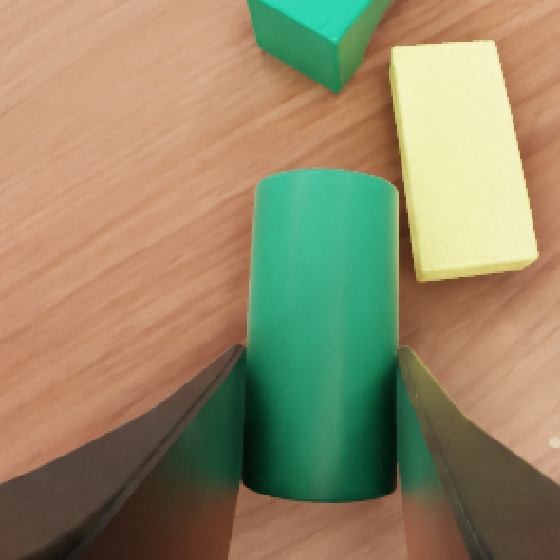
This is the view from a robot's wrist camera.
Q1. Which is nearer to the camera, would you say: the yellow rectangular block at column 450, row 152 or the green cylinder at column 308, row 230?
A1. the green cylinder

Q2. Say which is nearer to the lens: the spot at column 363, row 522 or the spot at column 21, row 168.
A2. the spot at column 363, row 522

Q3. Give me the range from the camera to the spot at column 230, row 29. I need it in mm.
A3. 170 millimetres

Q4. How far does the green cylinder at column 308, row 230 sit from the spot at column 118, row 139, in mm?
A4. 84 millimetres

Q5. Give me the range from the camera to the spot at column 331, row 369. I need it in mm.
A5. 105 millimetres

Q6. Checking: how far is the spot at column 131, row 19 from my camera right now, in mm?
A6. 174 millimetres

